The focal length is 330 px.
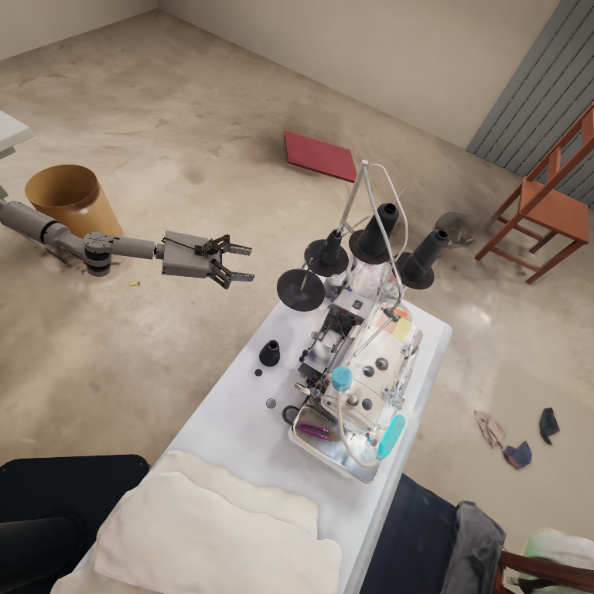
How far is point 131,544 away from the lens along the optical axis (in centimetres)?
63.7

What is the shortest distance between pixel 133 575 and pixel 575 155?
240.6 centimetres

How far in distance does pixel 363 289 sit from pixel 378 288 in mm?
49

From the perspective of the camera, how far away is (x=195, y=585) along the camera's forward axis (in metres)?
0.619

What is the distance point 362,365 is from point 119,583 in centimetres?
63.9

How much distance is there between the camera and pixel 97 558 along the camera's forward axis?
2.059 feet

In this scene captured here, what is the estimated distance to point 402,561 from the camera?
97.9 centimetres

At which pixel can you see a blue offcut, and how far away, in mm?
(524, 456), 1693 mm

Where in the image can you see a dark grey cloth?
(463, 565)

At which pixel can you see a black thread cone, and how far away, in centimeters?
(332, 247), 87.2 centimeters

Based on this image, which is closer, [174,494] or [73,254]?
[174,494]

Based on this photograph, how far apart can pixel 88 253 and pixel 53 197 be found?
5.125 feet

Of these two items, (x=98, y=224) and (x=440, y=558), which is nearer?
(x=440, y=558)

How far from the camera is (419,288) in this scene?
34.69 inches

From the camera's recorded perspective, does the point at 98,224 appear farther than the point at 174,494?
Yes

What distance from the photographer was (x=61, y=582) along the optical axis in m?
0.646

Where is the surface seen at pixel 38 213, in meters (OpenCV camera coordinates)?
(-0.529, -0.170, 0.672)

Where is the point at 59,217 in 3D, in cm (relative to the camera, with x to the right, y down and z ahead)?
(-119.0, -39.7, 164.4)

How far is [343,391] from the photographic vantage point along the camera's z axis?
0.679 metres

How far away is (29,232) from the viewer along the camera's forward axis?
66.2 cm
